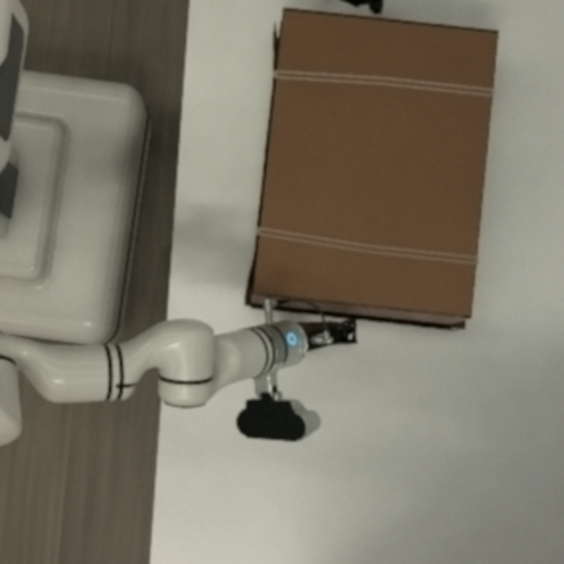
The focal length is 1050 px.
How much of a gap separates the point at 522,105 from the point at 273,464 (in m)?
0.626

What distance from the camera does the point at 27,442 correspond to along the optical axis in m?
2.189

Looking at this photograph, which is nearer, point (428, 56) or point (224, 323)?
point (428, 56)

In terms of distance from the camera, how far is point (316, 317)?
1489mm

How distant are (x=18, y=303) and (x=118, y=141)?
352 millimetres

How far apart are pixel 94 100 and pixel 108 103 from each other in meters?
0.027

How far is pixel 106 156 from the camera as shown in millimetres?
1949

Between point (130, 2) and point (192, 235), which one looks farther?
point (130, 2)

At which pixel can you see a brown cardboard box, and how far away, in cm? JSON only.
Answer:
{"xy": [373, 240], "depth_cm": 135.0}

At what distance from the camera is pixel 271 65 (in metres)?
1.518

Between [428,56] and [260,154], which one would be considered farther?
[260,154]

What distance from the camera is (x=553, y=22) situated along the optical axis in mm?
1536

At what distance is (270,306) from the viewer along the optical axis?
4.018 feet

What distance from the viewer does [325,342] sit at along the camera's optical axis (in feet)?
4.095

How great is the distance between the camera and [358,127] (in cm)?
136.2

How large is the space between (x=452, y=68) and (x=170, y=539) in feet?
2.442

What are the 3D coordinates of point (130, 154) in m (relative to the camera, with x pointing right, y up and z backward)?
(-0.284, 0.239, -1.970)

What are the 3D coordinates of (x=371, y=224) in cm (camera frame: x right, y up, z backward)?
(11.5, 7.4, -135.2)
